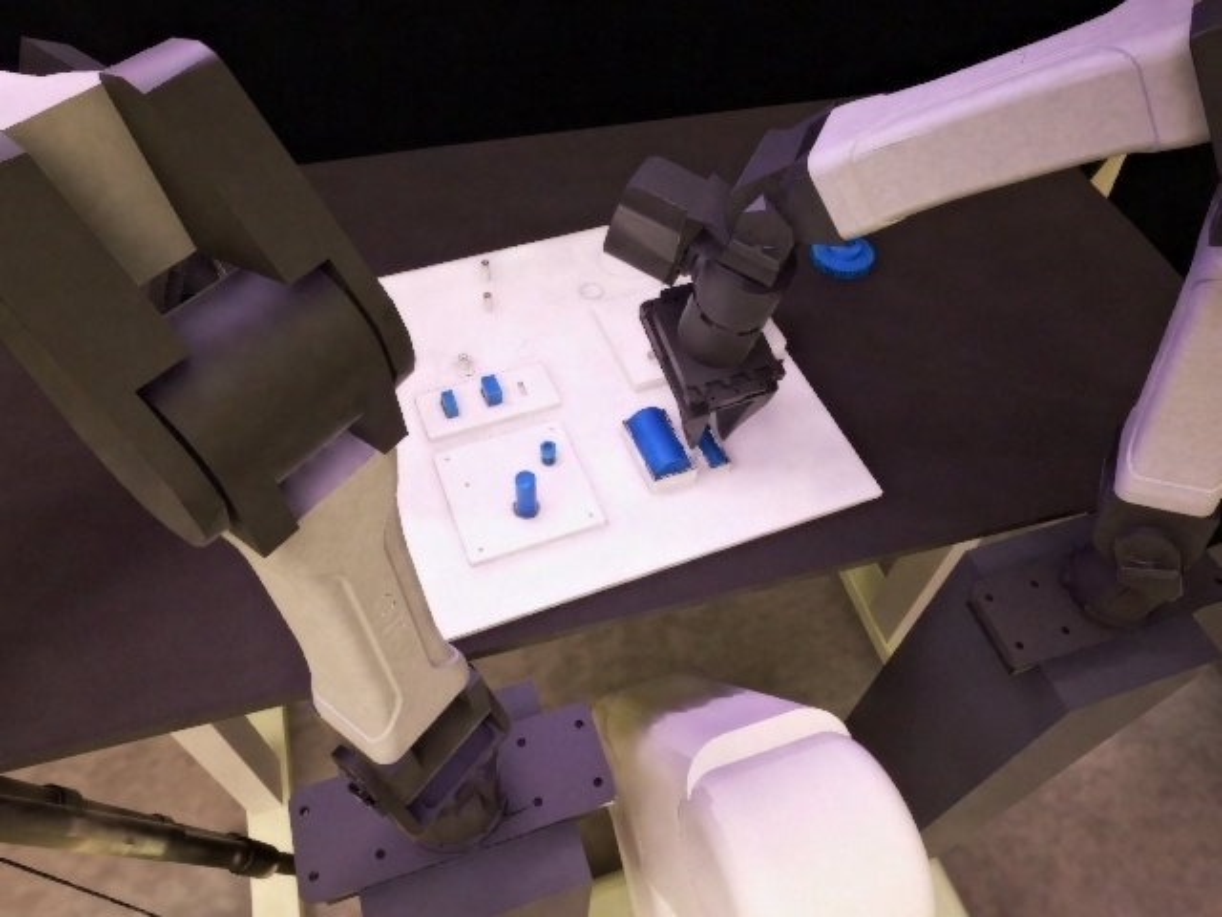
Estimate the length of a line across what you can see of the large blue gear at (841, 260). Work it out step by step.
Actual size ≈ 6.3 cm
Edges: (813, 265), (874, 255)
Size in pixels = sqrt((874 - 813)^2 + (265 - 255)^2) = 62 px
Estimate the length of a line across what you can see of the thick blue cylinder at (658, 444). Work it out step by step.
Actual size ≈ 6.1 cm
Edges: (639, 410), (674, 473)
Size in pixels = sqrt((674 - 639)^2 + (473 - 410)^2) = 72 px
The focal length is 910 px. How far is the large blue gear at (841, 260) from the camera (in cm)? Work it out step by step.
Depth = focal length * actual size / size in pixels = 910 * 6.3 / 62 = 92.5 cm
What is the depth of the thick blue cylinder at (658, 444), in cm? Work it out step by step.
Depth = focal length * actual size / size in pixels = 910 * 6.1 / 72 = 77.1 cm
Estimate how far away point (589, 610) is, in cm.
68.0
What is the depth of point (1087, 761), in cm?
161.9
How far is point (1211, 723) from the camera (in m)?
1.674
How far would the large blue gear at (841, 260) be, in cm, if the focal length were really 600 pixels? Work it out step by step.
Depth = focal length * actual size / size in pixels = 600 * 6.3 / 62 = 61.0 cm
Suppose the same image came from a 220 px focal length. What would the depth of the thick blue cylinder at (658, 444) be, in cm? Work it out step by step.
Depth = focal length * actual size / size in pixels = 220 * 6.1 / 72 = 18.6 cm
